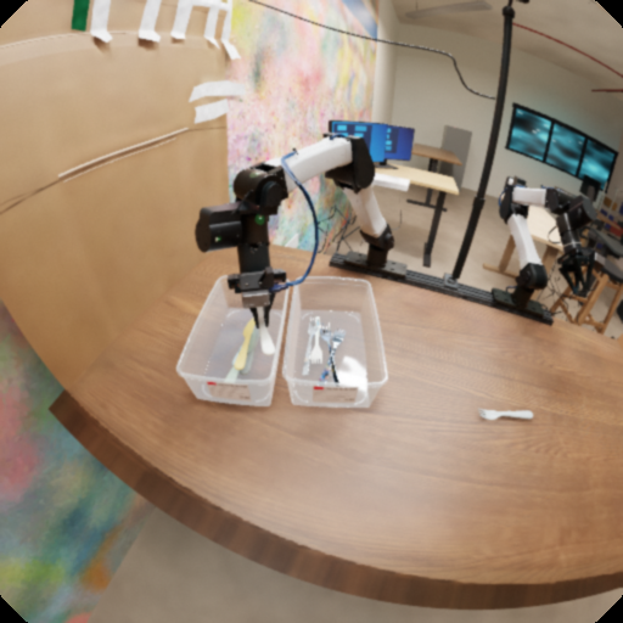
Relative to the camera, the clear plastic container seen at (x=346, y=306) sits at a depth of 0.750 metres.
From the lens, the spot at (x=576, y=400) is about 0.516 metres away.
The segment joining the yellow knife seen at (x=240, y=358) and the clear plastic container seen at (x=346, y=306) has a length of 0.307 metres.
The distance from the spot at (x=298, y=589) to the spot at (x=139, y=465) is 0.853 metres.
Judging by eye, the yellow knife seen at (x=240, y=358) is 0.594 metres from the camera.
